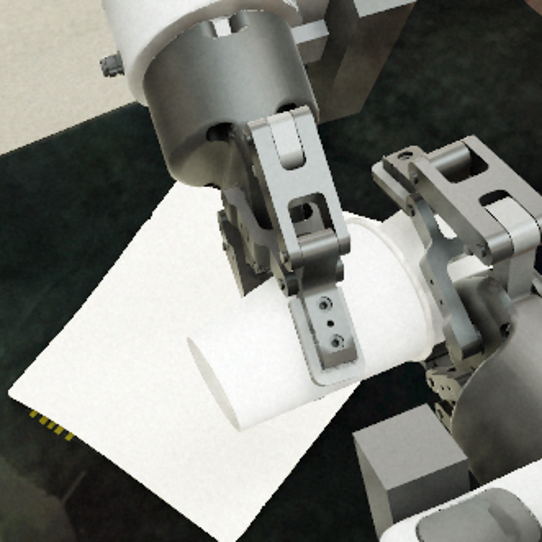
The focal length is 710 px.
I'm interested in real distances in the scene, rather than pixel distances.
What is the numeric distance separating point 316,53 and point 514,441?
0.222m

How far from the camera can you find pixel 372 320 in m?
0.311

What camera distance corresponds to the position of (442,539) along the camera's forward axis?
205mm

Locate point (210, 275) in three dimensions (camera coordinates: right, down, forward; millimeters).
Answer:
(-52, 6, 615)

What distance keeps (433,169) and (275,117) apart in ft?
0.202

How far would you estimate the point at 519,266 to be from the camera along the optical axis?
0.263 meters

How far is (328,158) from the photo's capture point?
0.722 metres

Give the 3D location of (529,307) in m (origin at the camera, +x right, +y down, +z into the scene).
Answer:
(0.089, 0.015, 0.267)

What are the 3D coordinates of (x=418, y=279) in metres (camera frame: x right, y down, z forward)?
(0.062, 0.006, 0.323)

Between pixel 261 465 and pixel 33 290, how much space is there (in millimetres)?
266

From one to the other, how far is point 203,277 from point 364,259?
31.2 cm

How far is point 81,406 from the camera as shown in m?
0.528

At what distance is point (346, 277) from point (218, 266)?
318 millimetres

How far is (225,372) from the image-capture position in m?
0.300

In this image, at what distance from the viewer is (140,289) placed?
0.606 metres

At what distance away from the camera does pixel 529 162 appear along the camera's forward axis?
2.323ft

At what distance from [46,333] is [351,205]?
293 millimetres

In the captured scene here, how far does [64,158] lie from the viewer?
73.6cm
